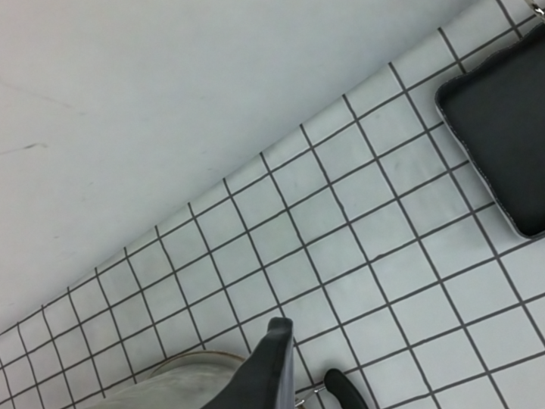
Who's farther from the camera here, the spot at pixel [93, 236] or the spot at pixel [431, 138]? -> the spot at pixel [93, 236]
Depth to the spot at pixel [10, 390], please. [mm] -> ~533mm
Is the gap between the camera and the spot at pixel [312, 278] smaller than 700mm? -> yes
